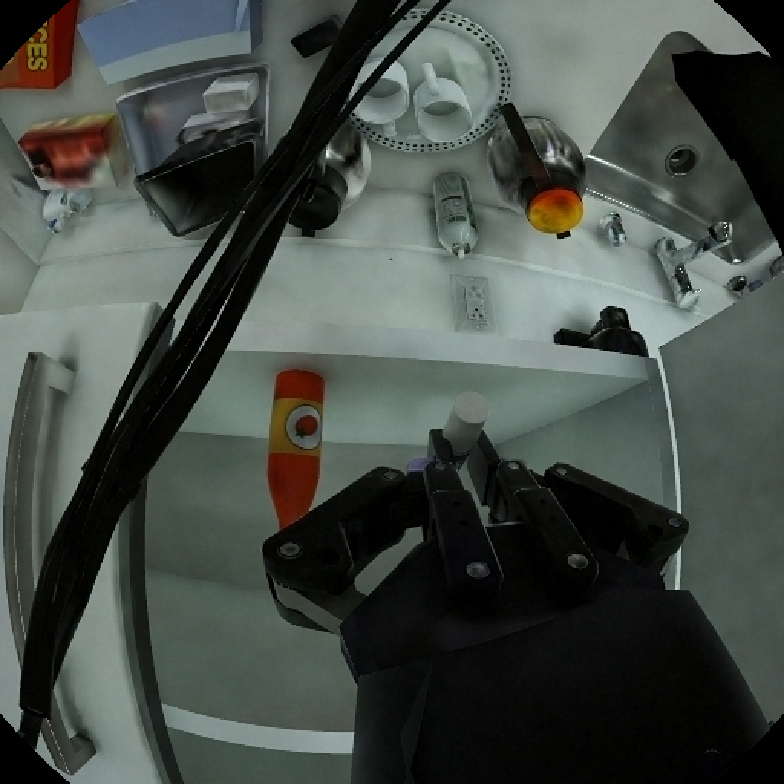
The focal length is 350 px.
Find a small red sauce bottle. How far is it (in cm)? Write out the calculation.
Pixel: (302, 454)
Edge pixels: (268, 448), (321, 452)
Apparent span = √((321 - 268)² + (452 - 448)²) = 53 px
True span ≈ 3.1 cm
Distance = focal length · true span / apparent span = 350 · 3.1 / 53 = 20.5 cm
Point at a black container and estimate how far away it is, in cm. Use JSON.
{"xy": [219, 170], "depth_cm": 46.0}
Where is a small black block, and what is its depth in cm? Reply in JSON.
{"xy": [326, 37], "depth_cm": 27.5}
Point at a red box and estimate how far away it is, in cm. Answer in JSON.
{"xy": [91, 155], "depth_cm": 35.5}
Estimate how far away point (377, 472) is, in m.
0.119
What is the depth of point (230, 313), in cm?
6.6
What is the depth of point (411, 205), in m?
0.603
